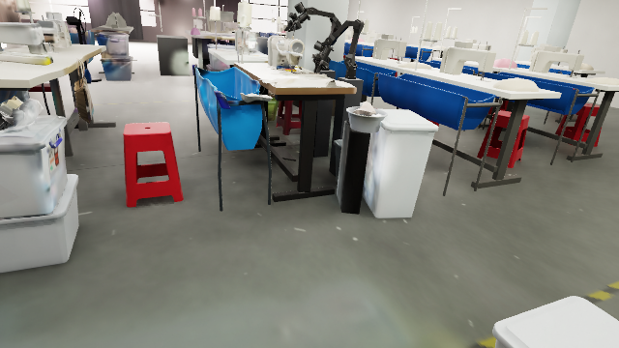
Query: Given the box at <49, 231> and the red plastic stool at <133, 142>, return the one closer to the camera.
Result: Closer: the box
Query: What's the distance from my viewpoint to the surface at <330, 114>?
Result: Maybe 3.13 meters.
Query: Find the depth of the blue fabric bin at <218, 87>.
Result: 2.99 meters.
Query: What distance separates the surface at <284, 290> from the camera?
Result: Approximately 1.64 meters.
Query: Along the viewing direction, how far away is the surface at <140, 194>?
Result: Estimated at 2.22 meters.
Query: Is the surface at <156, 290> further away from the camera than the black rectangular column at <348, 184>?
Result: No.
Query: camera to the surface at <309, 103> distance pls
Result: About 2.23 meters.
